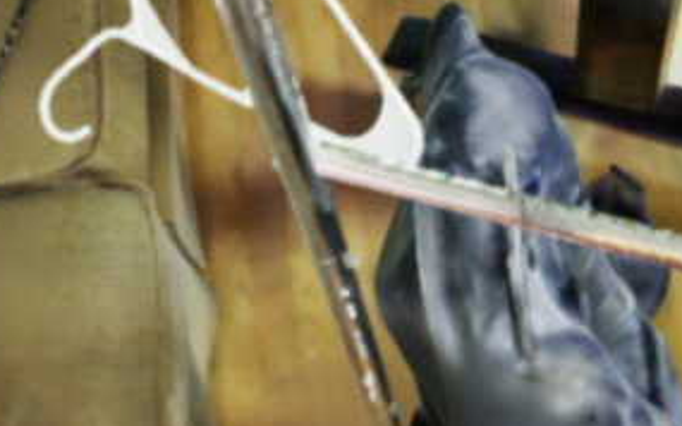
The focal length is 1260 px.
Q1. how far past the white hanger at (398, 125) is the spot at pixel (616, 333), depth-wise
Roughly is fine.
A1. 0.4 m

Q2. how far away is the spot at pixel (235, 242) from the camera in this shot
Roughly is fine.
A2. 1.7 m

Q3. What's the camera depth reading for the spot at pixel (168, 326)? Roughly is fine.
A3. 1.2 m

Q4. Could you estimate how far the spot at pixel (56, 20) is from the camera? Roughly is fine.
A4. 1.3 m

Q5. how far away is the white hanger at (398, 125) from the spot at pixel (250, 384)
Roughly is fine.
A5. 0.9 m

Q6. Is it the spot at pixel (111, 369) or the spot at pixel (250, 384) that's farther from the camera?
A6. The spot at pixel (250, 384)

